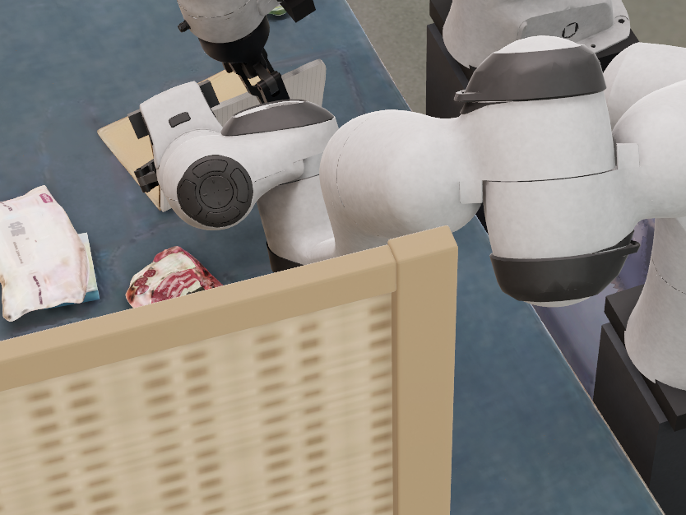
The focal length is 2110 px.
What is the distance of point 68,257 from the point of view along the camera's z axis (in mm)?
2305

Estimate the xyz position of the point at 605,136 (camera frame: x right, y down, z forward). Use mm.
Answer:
(210, -97, 1690)

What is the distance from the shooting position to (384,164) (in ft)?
5.635

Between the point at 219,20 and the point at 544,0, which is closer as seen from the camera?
the point at 219,20

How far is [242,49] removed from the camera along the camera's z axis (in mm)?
2165

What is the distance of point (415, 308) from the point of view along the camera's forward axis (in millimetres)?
1113

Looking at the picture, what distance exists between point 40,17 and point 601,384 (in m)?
0.835

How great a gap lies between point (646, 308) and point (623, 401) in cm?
15.5

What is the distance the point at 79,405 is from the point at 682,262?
1.072 m

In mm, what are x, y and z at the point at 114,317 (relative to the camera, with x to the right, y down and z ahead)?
(-115, 30, 1061)

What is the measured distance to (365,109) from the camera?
2.490 m

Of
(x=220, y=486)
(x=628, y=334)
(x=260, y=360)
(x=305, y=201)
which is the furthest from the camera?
(x=628, y=334)

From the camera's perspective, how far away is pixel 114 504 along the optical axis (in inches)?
46.59

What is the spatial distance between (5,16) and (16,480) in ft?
5.067

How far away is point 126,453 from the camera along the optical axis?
45.29 inches

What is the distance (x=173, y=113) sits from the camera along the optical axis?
2.096 meters

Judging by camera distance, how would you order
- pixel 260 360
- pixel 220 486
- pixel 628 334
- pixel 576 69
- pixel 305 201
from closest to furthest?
pixel 260 360
pixel 220 486
pixel 576 69
pixel 305 201
pixel 628 334

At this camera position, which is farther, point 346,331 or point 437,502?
point 437,502

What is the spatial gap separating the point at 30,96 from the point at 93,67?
0.086 m

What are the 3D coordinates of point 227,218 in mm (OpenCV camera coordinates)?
(-108, -37, 1972)

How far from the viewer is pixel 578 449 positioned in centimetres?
217.3

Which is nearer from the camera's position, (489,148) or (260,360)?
(260,360)

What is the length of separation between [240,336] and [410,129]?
65.0cm
